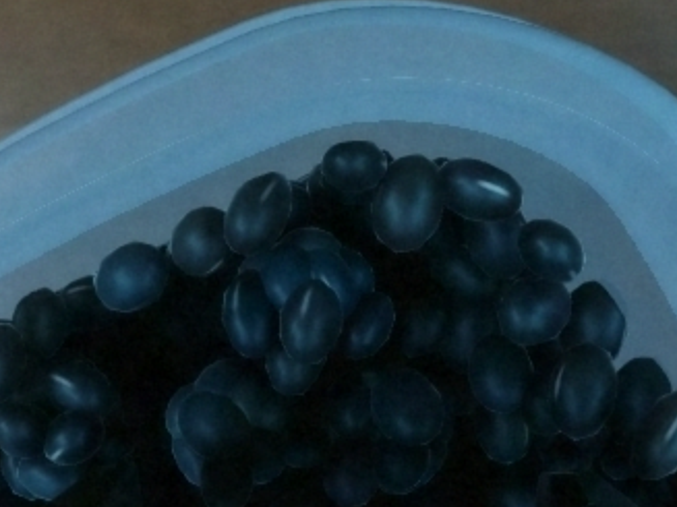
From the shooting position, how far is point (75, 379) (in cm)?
9.8

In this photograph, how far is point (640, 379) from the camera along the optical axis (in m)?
0.09

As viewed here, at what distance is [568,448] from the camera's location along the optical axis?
0.10m

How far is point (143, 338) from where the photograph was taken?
11.6cm

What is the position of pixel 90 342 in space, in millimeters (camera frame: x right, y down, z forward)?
(-36, 13, 114)

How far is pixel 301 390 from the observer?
0.10m

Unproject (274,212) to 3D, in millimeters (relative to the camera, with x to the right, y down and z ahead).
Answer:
(-8, -5, 95)

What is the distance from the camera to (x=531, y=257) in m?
0.09

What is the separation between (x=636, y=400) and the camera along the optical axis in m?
0.09

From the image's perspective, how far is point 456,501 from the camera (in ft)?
0.40

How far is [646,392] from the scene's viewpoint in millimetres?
92

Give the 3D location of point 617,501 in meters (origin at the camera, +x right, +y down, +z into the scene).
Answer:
(0.029, 0.026, 0.077)
